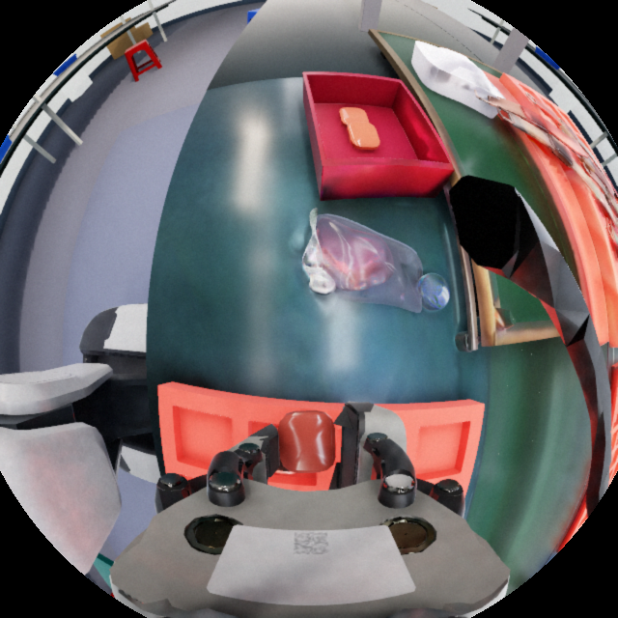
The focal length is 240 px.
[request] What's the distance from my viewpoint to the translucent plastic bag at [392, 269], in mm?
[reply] It's 178 mm away.
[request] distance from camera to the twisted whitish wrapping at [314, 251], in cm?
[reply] It's roughly 18.8 cm from the lens.
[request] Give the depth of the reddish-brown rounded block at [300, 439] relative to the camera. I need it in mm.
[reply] That's 122 mm.
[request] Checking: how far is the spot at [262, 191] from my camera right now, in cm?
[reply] Roughly 20.9 cm.
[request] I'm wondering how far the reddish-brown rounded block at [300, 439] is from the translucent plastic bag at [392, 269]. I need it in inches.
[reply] Around 5.4 in, point to point.
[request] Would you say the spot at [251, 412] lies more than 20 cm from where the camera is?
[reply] no
